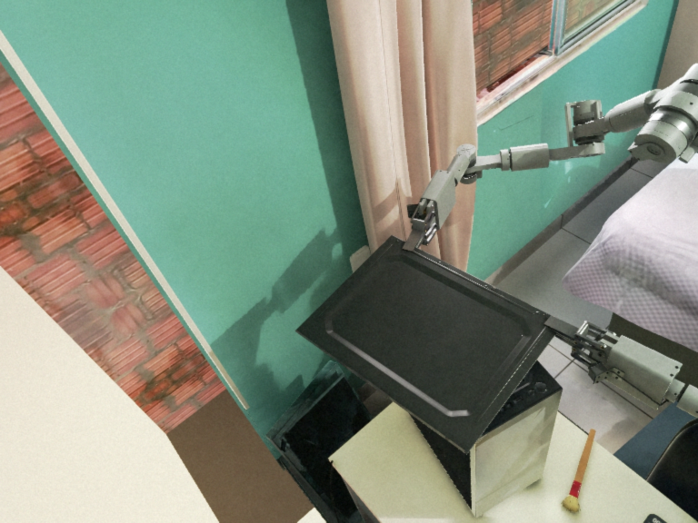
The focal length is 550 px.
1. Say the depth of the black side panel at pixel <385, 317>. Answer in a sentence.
Looking through the camera, the black side panel at pixel <385, 317> is about 1.07 m away.
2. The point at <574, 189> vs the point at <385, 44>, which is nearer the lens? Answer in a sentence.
Of the point at <574, 189> and the point at <385, 44>, the lower depth value goes to the point at <385, 44>.
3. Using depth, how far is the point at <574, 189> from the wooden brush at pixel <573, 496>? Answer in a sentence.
The direct distance between the point at <574, 189> and the wooden brush at pixel <573, 496> works out to 1.72 m.
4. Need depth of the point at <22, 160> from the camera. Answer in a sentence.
The depth of the point at <22, 160> is 2.01 m.
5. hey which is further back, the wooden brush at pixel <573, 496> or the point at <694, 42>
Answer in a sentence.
Out of the wooden brush at pixel <573, 496> and the point at <694, 42>, the one further from the camera is the point at <694, 42>.
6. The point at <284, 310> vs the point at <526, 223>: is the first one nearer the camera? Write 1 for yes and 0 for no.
1
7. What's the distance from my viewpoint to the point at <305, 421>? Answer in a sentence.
The estimated depth of the point at <305, 421> from the camera is 1.66 m.
